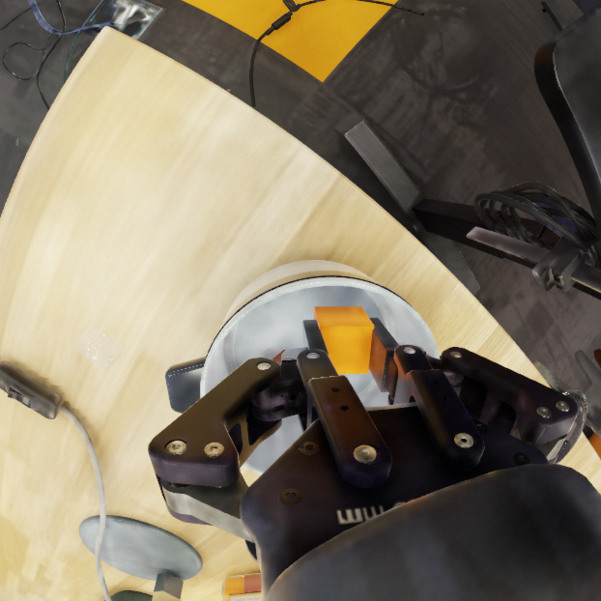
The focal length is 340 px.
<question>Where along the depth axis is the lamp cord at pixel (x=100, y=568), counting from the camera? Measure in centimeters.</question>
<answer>23.0 centimeters</answer>
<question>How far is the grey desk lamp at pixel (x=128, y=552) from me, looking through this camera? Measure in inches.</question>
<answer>11.0 inches</answer>
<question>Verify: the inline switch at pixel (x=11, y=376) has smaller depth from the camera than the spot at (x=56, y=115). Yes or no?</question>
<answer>No</answer>
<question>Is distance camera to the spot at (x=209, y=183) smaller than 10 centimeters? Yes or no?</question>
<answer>No</answer>
